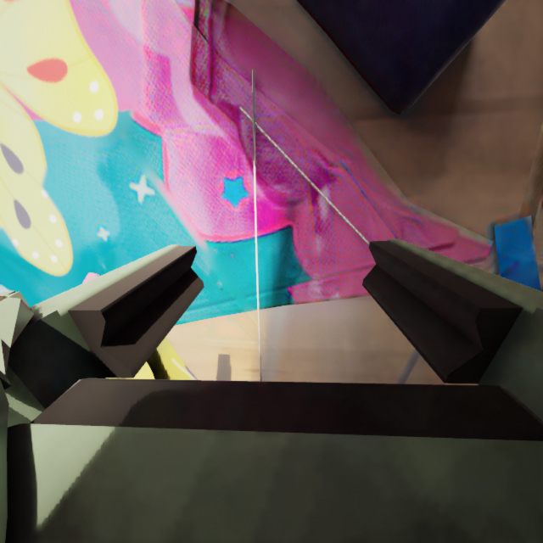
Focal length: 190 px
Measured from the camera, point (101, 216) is 7 inches away.
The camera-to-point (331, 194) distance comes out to 6 inches.
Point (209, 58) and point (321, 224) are 6 inches apart.
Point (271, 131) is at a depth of 6 inches.
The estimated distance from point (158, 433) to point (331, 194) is 7 inches.
